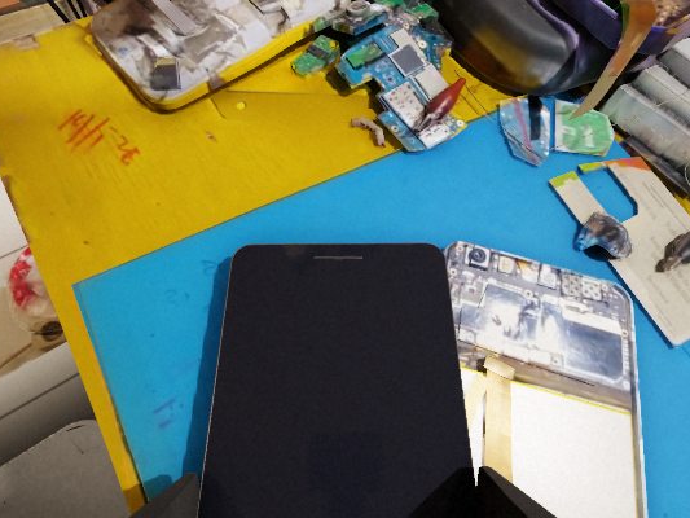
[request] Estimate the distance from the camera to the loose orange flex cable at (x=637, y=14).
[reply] Looks like 158 mm.
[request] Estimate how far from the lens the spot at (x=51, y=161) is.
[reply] 164 mm from the camera.
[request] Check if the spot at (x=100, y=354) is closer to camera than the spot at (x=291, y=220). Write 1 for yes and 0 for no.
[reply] 1
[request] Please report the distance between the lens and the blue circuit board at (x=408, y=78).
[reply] Looks like 194 mm.
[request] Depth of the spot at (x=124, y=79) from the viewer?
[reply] Around 186 mm.
